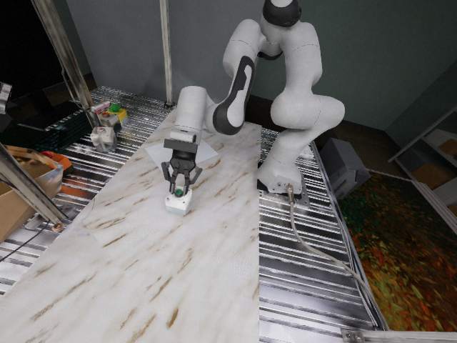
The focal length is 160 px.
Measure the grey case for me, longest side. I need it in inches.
13

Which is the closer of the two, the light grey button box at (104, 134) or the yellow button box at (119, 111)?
light grey button box

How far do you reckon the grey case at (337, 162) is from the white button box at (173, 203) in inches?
34

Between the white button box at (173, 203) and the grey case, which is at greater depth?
grey case

